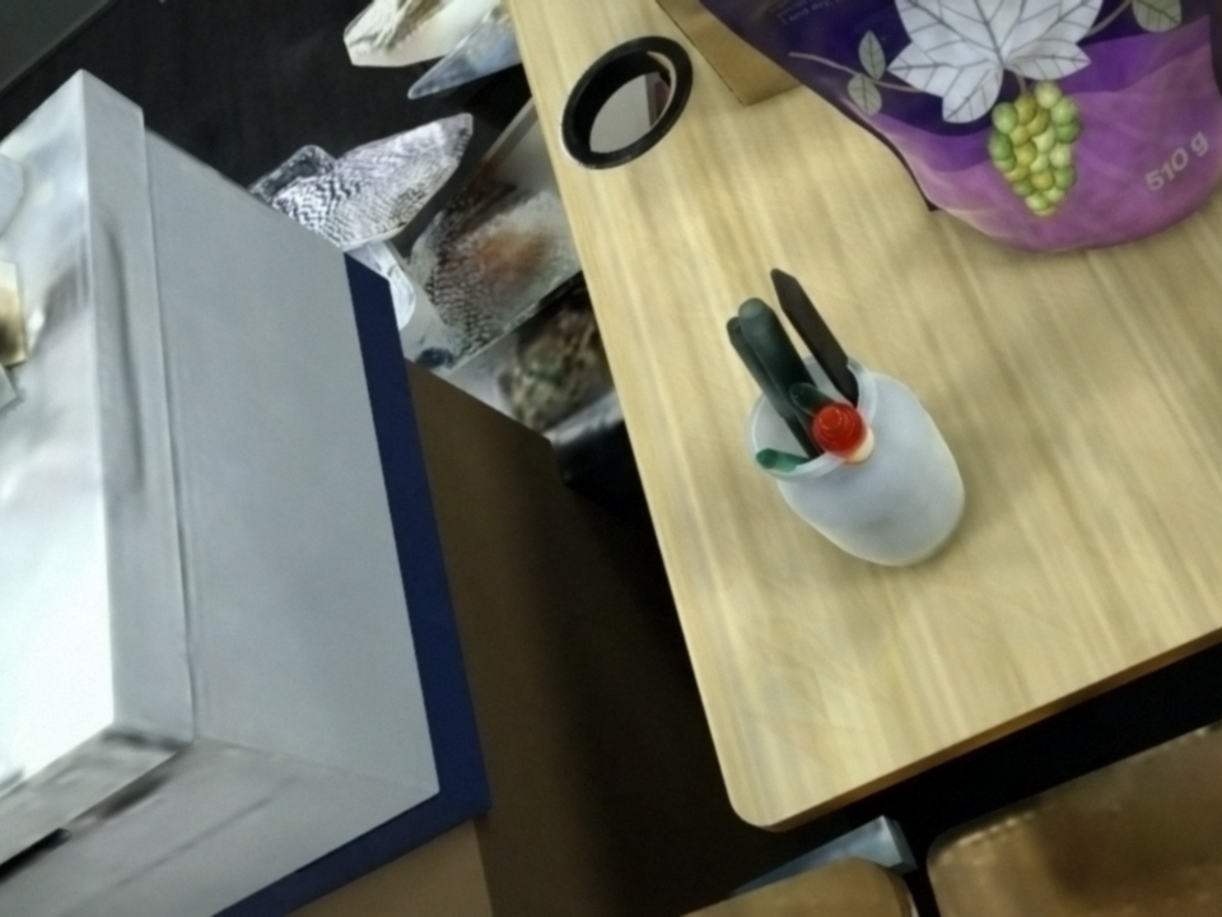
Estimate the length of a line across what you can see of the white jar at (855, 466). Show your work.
Actual size ≈ 6.8 cm
Edge pixels: (798, 514), (926, 410)
Size in the image = √((926 − 798)² + (514 − 410)²) = 165 px
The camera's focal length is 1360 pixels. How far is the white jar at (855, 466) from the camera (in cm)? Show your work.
Depth = focal length × actual size / size in the image = 1360 × 6.8 / 165 = 56.0 cm
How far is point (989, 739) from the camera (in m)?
0.575
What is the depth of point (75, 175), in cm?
88.1
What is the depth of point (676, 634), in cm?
137.6
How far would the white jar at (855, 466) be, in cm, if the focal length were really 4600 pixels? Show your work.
Depth = focal length × actual size / size in the image = 4600 × 6.8 / 165 = 189.6 cm
